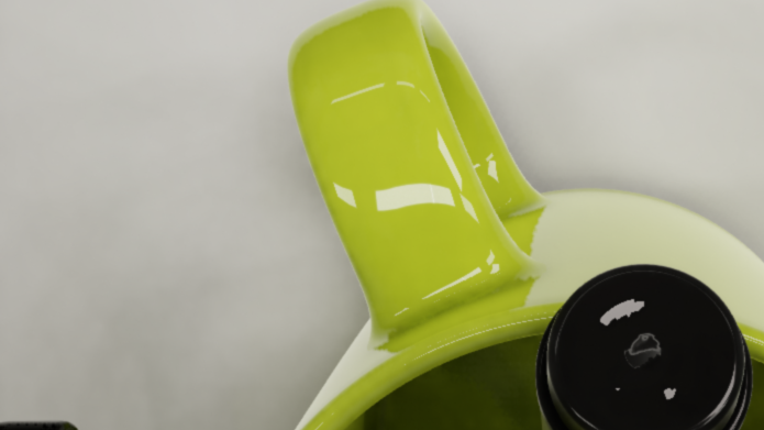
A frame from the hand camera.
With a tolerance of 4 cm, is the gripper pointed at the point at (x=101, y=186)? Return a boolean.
false
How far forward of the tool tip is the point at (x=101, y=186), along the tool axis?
Still 106 mm.
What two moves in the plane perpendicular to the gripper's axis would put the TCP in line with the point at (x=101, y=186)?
Shift 84 mm to the left and 32 mm down.
